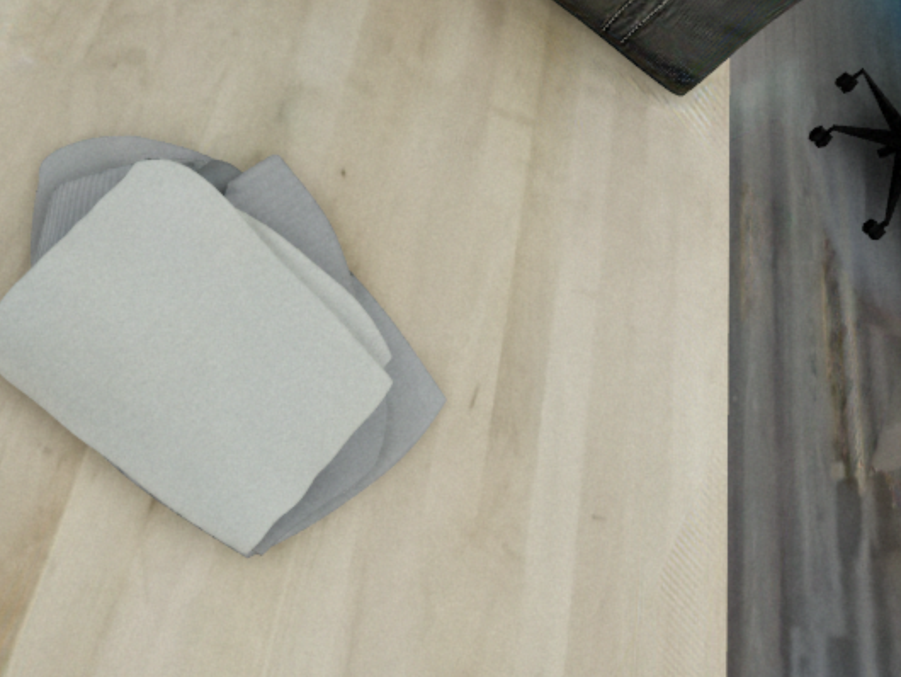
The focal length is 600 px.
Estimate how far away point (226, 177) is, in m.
0.38
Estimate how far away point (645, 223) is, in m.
0.56
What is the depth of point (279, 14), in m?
0.46
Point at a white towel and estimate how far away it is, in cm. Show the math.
Position in the image: (226, 390)
Edges: (60, 240), (331, 459)
Size in pixels = √((331 − 60)² + (459 − 240)²) = 348 px
Real size ≈ 18.7 cm
Distance = focal length × real size ÷ size in pixels = 600 × 18.7 ÷ 348 = 32.2 cm
